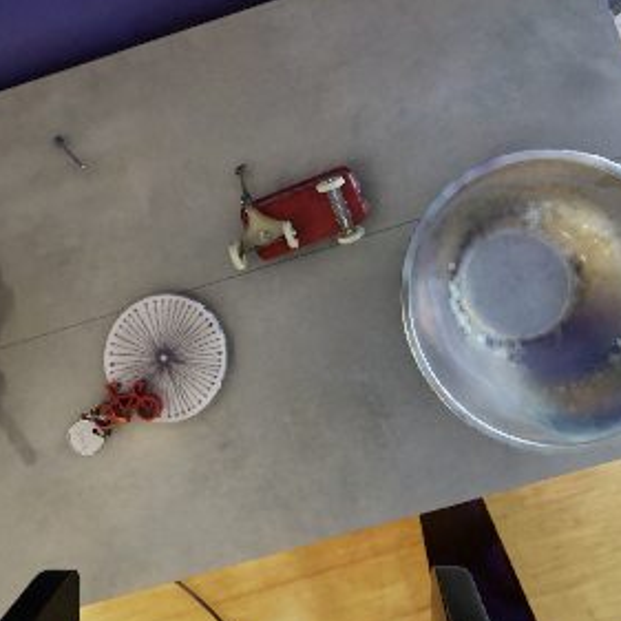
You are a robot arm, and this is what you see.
How far is the white coaster at (195, 367) located from the point at (122, 420) (inches)? A rough figure will do. Digits only.
Answer:
3
what depth is the point at (615, 560) at
Use inches. A rough figure will do. Digits only.
Answer:
47
Is the point at (122, 420) located more distant from the camera compared to the red toy trailer at (292, 208)? Write 1 for yes and 0 for no.
Answer:
1
Tell me the distance from the viewpoint to the point at (613, 45). Use inches. A rough figure will do. Digits only.
Answer:
13
So which is further, the white coaster at (195, 367) or the point at (403, 538)?
Answer:
point at (403, 538)
